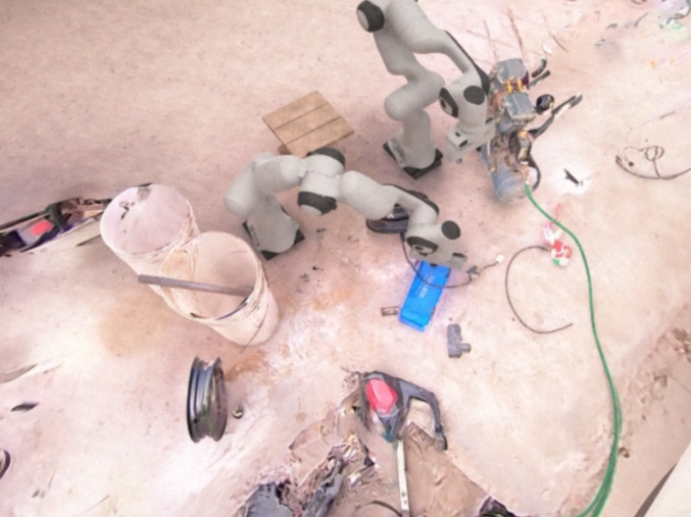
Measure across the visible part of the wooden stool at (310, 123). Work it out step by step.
True size ≈ 26.2 cm
Opposite edges: (279, 139), (337, 111)
Size in the image = sqrt((337 - 279)^2 + (139 - 111)^2) = 64 px
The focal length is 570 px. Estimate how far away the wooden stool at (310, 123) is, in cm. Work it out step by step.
Depth = focal length * true size / size in the image = 570 * 26.2 / 64 = 233.3 cm
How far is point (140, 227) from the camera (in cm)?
206.2
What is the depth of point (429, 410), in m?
1.987
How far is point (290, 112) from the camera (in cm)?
229.6
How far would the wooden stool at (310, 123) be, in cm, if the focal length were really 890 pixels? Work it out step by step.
Depth = focal length * true size / size in the image = 890 * 26.2 / 64 = 364.3 cm
